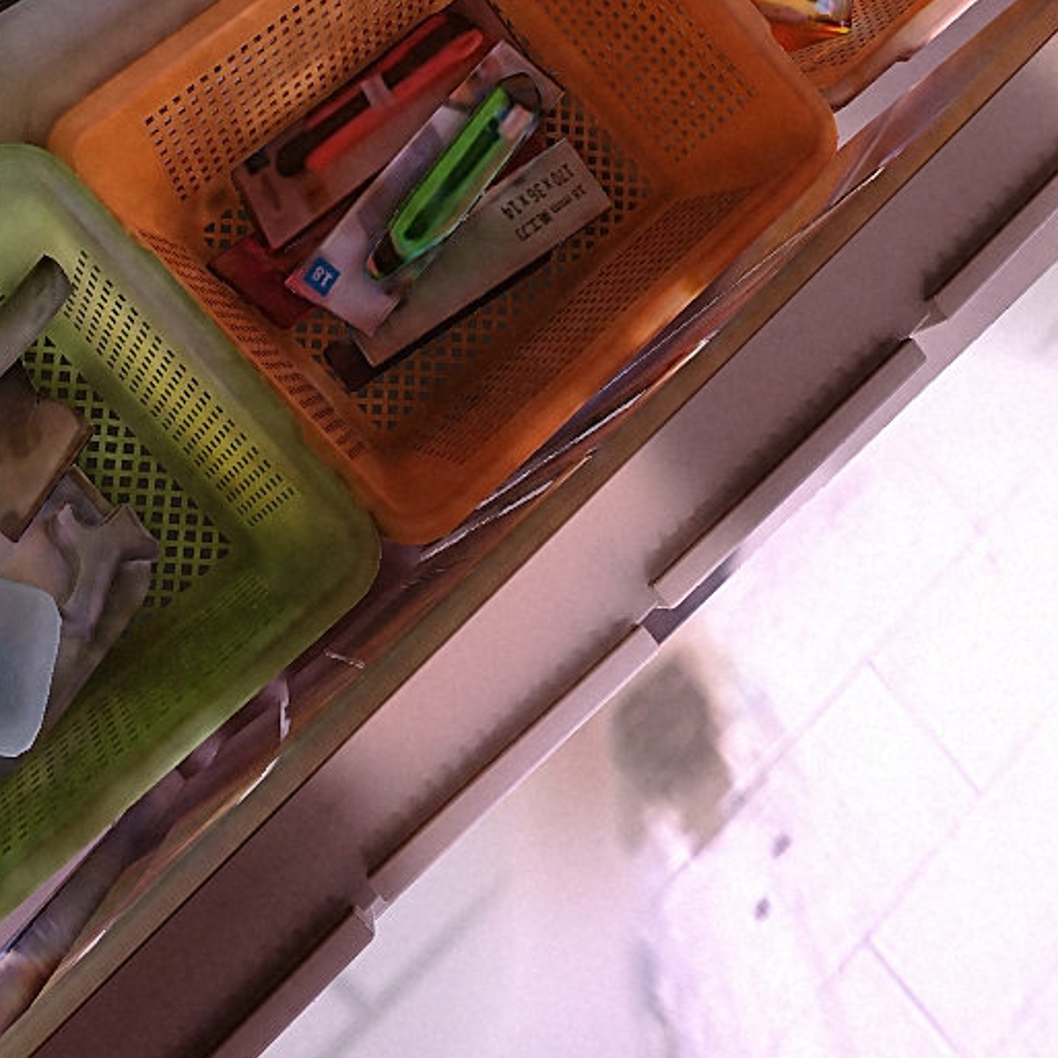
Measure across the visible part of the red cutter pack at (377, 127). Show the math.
Real size ~ 5.5 cm
Edge pixels: (343, 84), (398, 153)
Size in pixels = sqrt((398 - 343)**2 + (153 - 84)**2) = 88 px
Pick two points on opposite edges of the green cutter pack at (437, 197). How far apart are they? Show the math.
Real size ~ 5.8 cm
Edge pixels: (392, 159), (463, 219)
Size in pixels = sqrt((463 - 392)**2 + (219 - 159)**2) = 93 px
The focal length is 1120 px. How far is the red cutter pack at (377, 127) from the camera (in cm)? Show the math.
Depth = focal length * real size / size in pixels = 1120 * 5.5 / 88 = 70.0 cm
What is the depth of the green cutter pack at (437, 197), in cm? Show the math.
Depth = focal length * real size / size in pixels = 1120 * 5.8 / 93 = 69.8 cm
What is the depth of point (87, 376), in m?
0.66
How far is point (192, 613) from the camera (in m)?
0.66
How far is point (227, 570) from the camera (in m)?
0.67
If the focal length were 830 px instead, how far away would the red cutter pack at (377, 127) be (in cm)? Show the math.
Depth = focal length * real size / size in pixels = 830 * 5.5 / 88 = 51.9 cm
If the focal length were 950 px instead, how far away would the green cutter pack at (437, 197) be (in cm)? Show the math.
Depth = focal length * real size / size in pixels = 950 * 5.8 / 93 = 59.2 cm
